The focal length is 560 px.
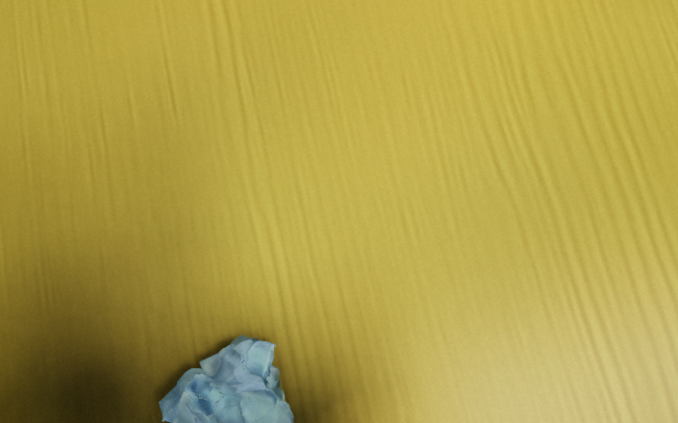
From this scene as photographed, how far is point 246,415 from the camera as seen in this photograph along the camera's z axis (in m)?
0.186

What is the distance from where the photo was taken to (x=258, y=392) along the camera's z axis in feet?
0.642

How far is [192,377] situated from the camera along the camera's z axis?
19.6 centimetres

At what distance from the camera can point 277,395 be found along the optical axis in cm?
19.9

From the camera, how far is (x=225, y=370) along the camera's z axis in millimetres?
198

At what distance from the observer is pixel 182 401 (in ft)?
0.612

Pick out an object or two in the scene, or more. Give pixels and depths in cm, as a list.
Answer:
- crumpled light blue paper (227, 420): 18.6 cm

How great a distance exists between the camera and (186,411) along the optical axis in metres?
0.185

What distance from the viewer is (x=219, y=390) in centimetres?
19.3
